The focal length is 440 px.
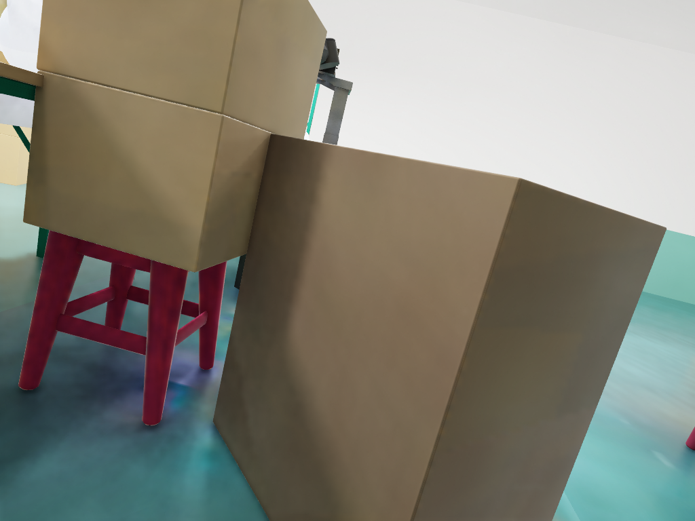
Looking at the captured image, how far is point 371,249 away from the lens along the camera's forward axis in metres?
0.690

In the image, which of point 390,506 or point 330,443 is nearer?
point 390,506

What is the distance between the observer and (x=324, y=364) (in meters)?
0.769

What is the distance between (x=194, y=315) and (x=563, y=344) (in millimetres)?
1043

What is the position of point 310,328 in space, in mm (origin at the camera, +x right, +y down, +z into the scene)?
(-68, 126, 810)

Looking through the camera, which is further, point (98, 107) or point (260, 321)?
point (260, 321)

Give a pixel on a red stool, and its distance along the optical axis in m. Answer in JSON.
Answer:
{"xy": [159, 322], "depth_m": 1.016}

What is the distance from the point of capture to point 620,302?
76.9cm

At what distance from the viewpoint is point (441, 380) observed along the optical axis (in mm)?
564

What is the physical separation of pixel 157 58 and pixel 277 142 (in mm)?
282

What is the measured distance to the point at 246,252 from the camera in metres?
1.051

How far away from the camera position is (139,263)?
1.023 m

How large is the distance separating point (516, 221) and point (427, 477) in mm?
349

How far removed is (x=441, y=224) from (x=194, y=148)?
0.469 metres

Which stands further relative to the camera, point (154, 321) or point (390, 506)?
point (154, 321)

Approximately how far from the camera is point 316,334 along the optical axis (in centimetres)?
79.4

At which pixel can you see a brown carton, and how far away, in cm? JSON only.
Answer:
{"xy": [486, 390], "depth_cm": 59.4}

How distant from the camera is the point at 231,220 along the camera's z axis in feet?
3.008

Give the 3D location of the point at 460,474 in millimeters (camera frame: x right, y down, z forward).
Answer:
(161, 304, 624)
